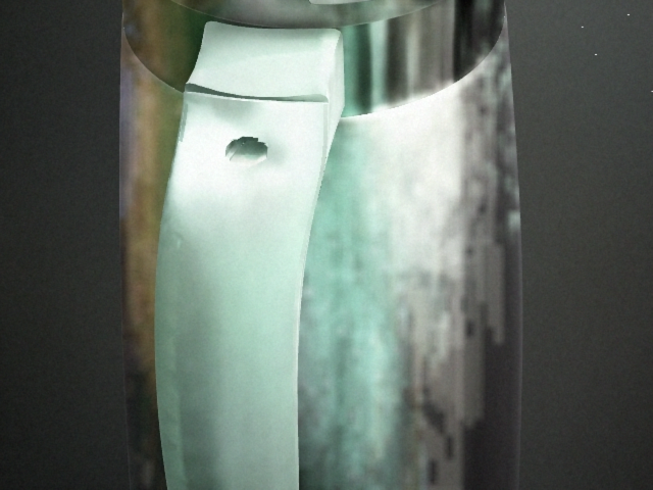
The scene depth at the surface at (370, 476) is 466 mm.
In this photo, of the surface at (212, 250) and the surface at (532, 94), the one closer to the camera is the surface at (212, 250).
Relative to the camera, the surface at (400, 447) sits at a depth of 464 mm.
From the lens, the surface at (396, 346) is about 448 mm away.
The surface at (76, 406) has a depth from the camera of 640 mm.
Judging by eye, the surface at (604, 289) is 678 mm from the camera.
